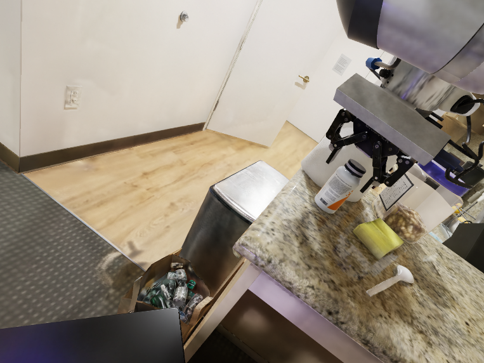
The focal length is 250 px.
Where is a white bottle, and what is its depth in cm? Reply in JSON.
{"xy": [349, 176], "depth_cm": 44.7}
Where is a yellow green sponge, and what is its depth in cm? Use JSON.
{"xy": [381, 244], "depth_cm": 46.6}
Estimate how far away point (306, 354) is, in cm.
102.5
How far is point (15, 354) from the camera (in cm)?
29.6
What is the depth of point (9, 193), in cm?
113.8
